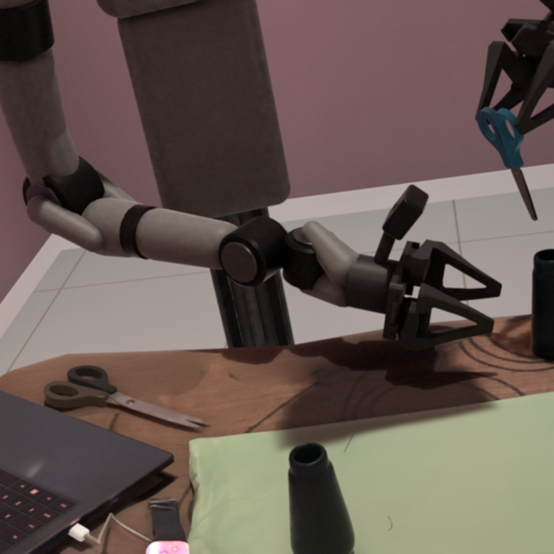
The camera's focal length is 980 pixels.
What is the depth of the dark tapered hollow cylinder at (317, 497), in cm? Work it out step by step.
True span ≈ 4.1 cm
Opposite edges: (289, 499), (343, 497)
Span in the image = √((343 − 289)² + (499 − 497)²) = 54 px
Depth = focal length × true span ÷ span in the image = 980 × 4.1 ÷ 54 = 74.4 cm
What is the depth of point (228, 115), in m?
1.207
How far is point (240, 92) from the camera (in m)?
1.195
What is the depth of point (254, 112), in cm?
120.6
